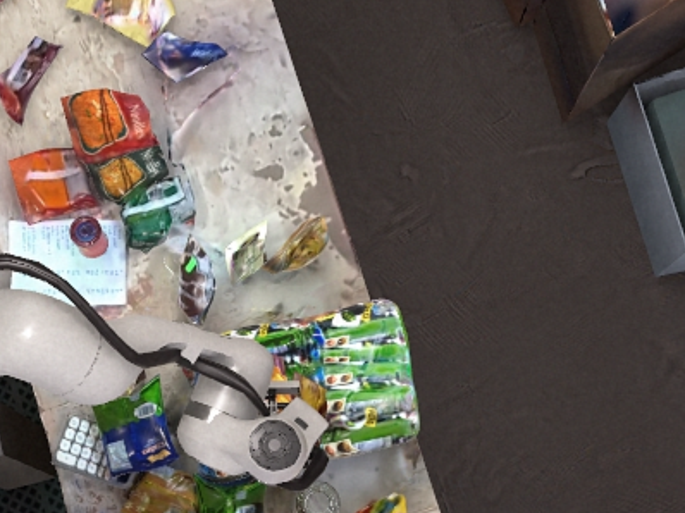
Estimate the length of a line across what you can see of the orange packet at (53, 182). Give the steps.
Physical size: about 12.7 cm
Endpoints: (17, 193), (87, 173)
Apparent size = sqrt((87 - 17)^2 + (193 - 173)^2) = 73 px
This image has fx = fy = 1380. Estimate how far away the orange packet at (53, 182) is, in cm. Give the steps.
Distance from the camera = focal length * physical size / apparent size = 1380 * 12.7 / 73 = 240.1 cm
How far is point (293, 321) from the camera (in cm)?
229.3
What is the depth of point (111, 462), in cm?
227.5
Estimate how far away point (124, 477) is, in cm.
230.4
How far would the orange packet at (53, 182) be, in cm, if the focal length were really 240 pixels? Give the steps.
Distance from the camera = focal length * physical size / apparent size = 240 * 12.7 / 73 = 41.8 cm
